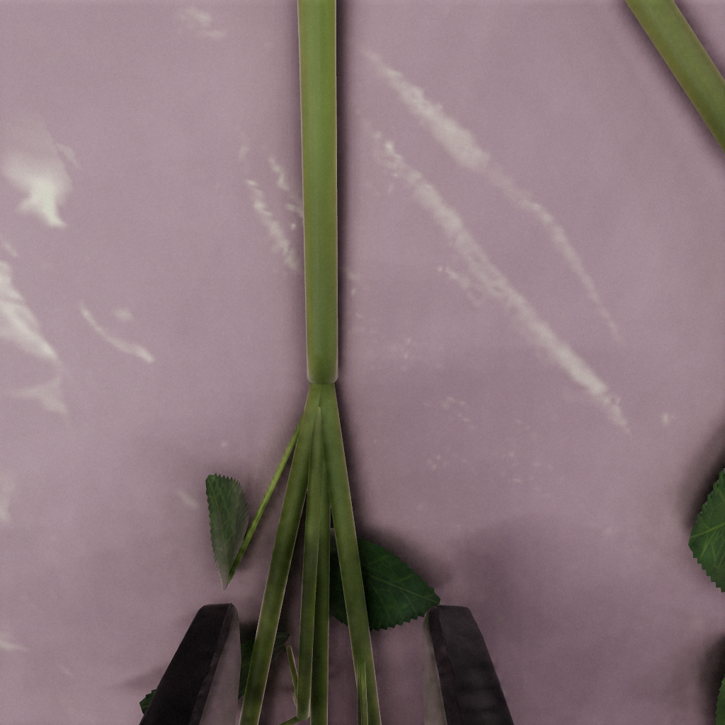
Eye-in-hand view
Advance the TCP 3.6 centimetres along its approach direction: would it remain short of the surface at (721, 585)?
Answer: no
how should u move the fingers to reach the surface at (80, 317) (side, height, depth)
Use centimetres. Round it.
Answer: 4 centimetres to the left / 5 centimetres up / 3 centimetres forward
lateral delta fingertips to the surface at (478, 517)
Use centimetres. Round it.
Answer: 3 centimetres to the right
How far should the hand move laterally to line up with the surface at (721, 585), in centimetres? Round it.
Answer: 7 centimetres to the right
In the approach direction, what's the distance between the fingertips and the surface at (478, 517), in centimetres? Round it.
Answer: 3 centimetres
